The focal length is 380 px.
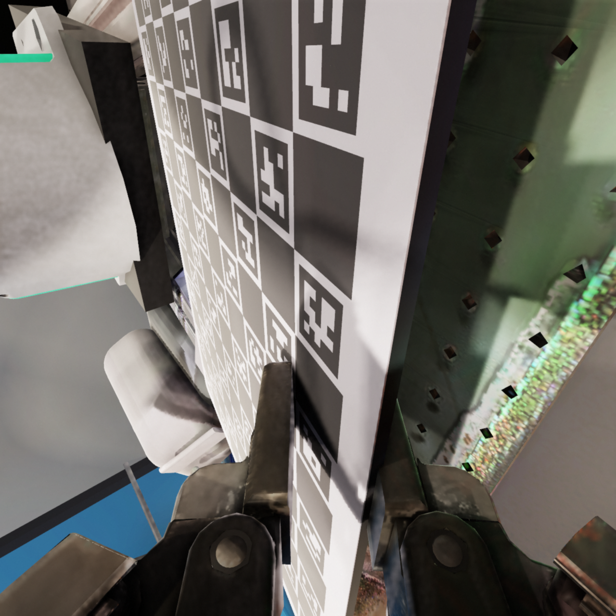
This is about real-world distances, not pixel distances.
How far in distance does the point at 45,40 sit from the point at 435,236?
0.779ft

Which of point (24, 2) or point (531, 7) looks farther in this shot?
point (24, 2)

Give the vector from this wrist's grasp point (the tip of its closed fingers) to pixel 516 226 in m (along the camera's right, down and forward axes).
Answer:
(0.059, -0.045, 0.020)

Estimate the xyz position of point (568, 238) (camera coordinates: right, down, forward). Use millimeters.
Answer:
(73, -19, 106)

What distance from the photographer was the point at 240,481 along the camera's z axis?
0.066 meters

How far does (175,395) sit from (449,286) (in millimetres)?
282

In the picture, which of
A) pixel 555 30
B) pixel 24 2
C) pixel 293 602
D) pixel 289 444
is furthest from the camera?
pixel 24 2

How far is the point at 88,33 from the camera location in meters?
0.206

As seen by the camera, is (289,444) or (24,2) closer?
(289,444)

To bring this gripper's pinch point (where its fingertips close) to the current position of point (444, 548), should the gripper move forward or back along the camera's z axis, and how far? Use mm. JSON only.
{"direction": "back", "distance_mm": 44}

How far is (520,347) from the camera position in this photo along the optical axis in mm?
129

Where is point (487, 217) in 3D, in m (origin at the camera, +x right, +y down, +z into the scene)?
(0.058, -0.029, 0.122)

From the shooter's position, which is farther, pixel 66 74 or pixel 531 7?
pixel 66 74

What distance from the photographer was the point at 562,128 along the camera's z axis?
98 millimetres

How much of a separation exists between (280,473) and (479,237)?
102 millimetres

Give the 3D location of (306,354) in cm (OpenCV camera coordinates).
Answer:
(0.0, 1.0, 7.8)

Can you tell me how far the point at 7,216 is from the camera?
0.200 m

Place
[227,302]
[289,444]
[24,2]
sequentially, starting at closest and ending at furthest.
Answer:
1. [289,444]
2. [227,302]
3. [24,2]

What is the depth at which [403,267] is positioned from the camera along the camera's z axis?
0.143ft

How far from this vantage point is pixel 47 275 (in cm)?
24.3

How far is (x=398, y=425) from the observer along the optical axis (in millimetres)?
73

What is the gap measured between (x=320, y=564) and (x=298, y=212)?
0.102 metres

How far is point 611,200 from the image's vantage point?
9.5cm

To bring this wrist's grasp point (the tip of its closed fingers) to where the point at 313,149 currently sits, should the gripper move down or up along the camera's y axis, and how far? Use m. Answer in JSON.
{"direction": "up", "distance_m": 0.043}

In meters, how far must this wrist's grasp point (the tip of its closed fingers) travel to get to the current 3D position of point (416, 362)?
0.087

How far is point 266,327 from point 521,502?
0.474 feet

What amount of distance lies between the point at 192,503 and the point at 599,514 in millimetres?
151
